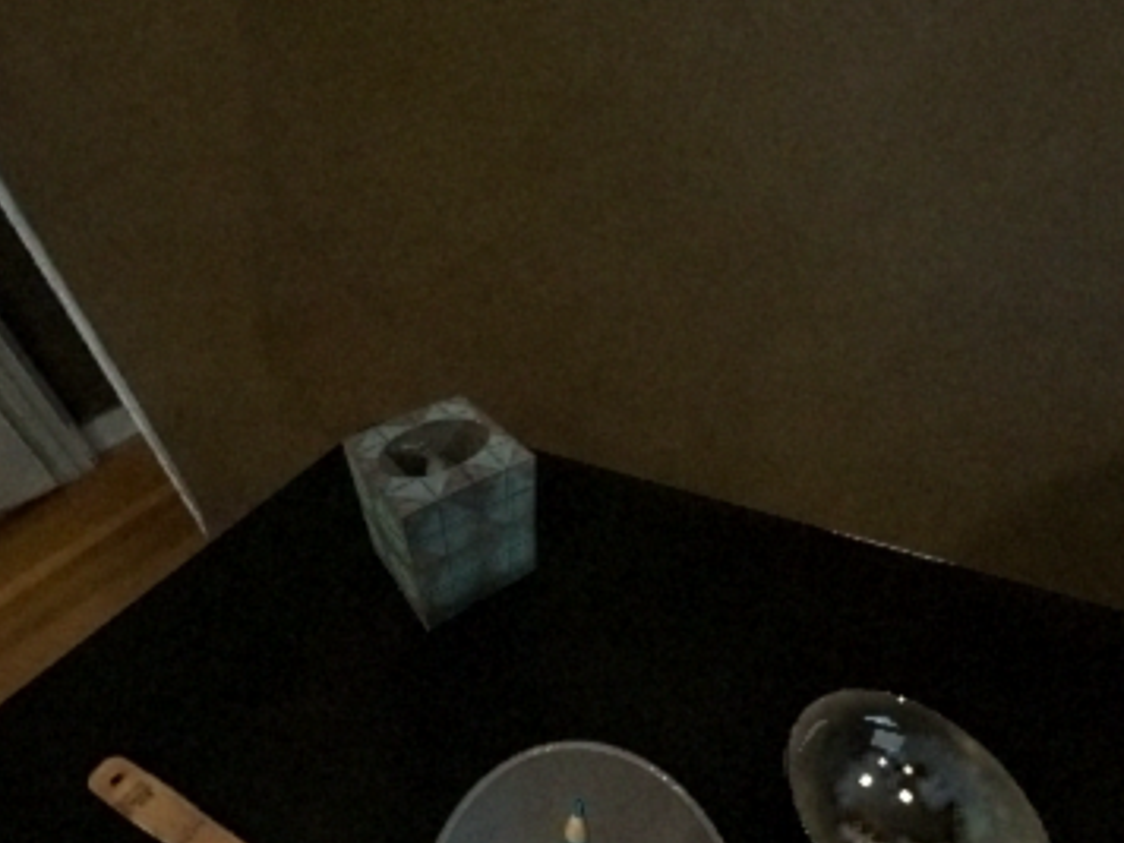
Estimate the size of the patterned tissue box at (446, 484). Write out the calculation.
Real span ≈ 16.7 cm
Edge pixels: (418, 411), (489, 596)
Apparent span = √((489 − 418)² + (596 − 411)²) = 198 px
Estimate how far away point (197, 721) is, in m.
0.37
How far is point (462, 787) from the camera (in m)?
0.33
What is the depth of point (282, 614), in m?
0.44
